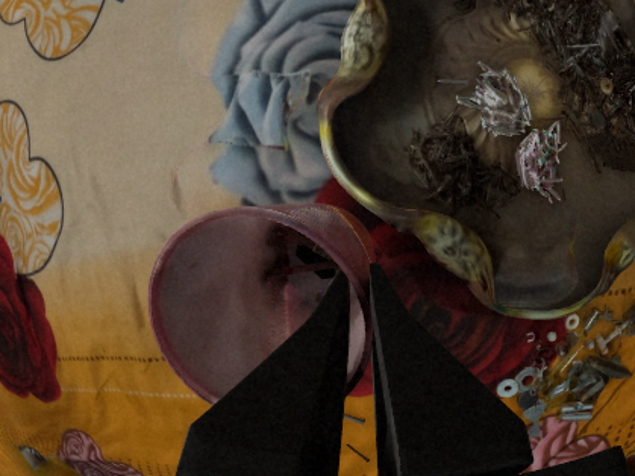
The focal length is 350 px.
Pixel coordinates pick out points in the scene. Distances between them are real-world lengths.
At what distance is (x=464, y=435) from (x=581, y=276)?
0.246 metres

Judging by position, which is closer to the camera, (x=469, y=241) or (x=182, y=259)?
(x=182, y=259)

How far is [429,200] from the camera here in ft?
0.795

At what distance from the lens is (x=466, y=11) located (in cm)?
21.7

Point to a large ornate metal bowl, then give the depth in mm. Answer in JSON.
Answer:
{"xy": [376, 105], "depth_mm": 239}

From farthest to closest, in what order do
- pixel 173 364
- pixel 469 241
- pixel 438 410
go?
pixel 469 241, pixel 173 364, pixel 438 410

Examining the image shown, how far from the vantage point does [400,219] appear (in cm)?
19.8

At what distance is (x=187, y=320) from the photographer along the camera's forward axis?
131 mm

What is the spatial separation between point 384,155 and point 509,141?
98 millimetres

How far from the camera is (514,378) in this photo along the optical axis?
26.4 cm

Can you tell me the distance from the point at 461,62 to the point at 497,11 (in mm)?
58

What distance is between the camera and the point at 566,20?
0.194 metres

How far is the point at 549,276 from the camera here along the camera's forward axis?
0.746 feet

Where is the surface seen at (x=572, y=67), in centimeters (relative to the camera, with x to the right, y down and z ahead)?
(19.8, -12.9, 20.2)

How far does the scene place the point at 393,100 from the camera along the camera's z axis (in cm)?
24.0

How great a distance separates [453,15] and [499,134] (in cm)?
10.0

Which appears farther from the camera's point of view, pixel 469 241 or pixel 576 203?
pixel 576 203

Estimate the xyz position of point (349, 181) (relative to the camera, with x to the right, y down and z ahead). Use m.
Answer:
(0.018, -0.033, 0.202)
